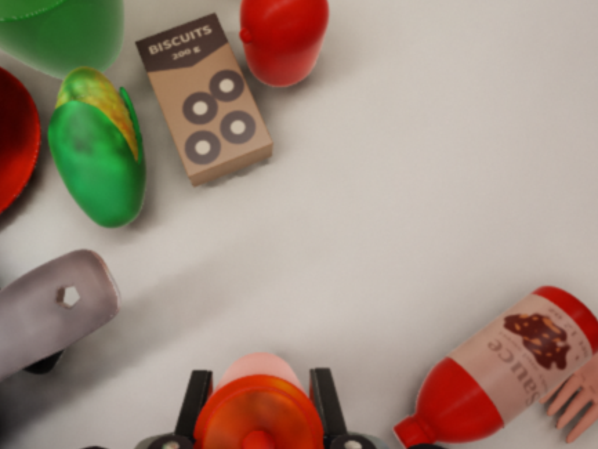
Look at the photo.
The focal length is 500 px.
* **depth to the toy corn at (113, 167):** 0.20 m
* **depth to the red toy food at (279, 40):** 0.20 m
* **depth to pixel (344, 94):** 0.26 m
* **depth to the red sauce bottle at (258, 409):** 0.13 m
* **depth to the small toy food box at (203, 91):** 0.23 m
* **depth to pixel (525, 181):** 0.26 m
